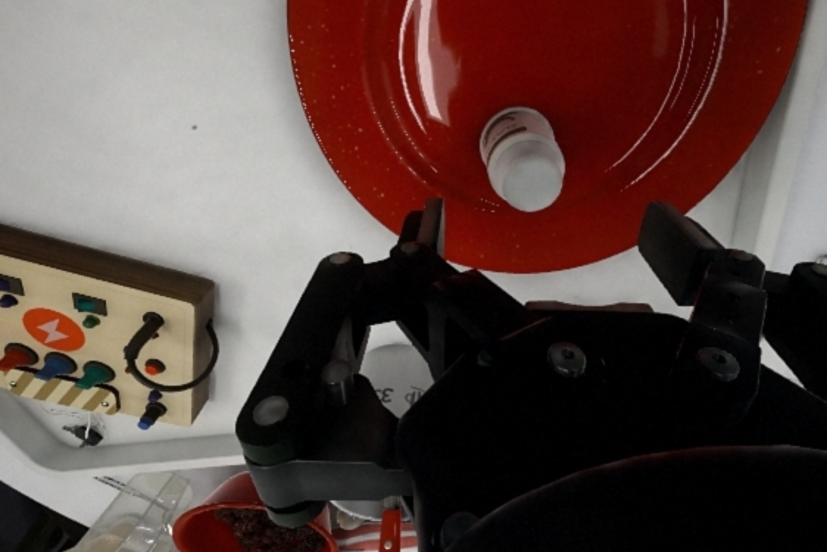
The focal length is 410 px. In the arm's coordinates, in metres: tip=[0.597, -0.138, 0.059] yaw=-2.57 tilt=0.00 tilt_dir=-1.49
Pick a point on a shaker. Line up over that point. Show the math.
Shaker: at (534, 161)
Where the gripper would land: (529, 186)
Error right in the picture ≈ 0.001 m
Error up in the picture ≈ 0.012 m
Picture right, in the arm's axes = (cos(yaw), sin(yaw)) = (cos(-2.57), sin(-2.57)) = (-0.841, -0.541)
Picture up, in the arm's axes = (-sin(yaw), cos(yaw)) = (0.541, -0.841)
Move = error right × picture right + error up × picture up = 0.001 × (-0.841, -0.541) + 0.012 × (0.541, -0.841) = (0.006, -0.011) m
Target = tip + move = (0.597, -0.138) + (0.006, -0.011) = (0.603, -0.149) m
Length of the move = √(0.006² + (-0.011)²) = 0.013 m
Lined up before moving (within 0.02 m)? 0.013 < 0.02, so yes
